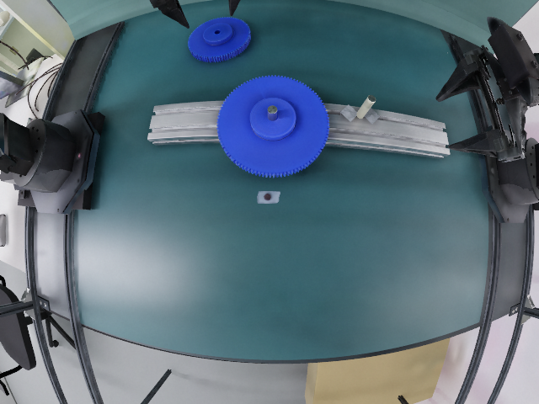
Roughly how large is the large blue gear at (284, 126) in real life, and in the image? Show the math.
Physical size ~ 15.0 cm
Edge pixels: (217, 126), (329, 126)
Size in pixels = 329 - 217 = 112 px
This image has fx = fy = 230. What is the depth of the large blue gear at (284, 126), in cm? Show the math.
Depth = focal length * physical size / size in pixels = 230 * 15.0 / 112 = 30.8 cm
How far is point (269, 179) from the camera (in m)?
0.340
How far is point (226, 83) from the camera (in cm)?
36.1
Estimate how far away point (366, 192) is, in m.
0.335
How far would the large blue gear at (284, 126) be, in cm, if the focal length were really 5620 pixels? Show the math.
Depth = focal length * physical size / size in pixels = 5620 * 15.0 / 112 = 752.7 cm
